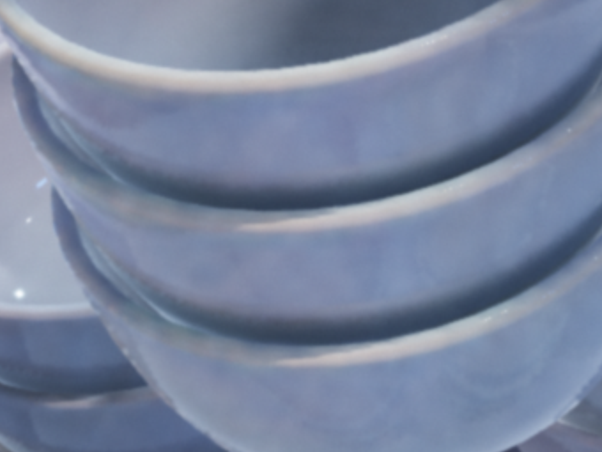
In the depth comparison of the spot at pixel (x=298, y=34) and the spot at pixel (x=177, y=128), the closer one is the spot at pixel (x=177, y=128).
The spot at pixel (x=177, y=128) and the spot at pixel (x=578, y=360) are 8.9cm apart.
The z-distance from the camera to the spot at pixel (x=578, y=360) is 44.9cm.
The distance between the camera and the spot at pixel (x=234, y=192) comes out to 41.4cm.
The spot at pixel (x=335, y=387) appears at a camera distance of 43.2cm.
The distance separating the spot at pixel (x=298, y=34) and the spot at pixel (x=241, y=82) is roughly 8.8cm.
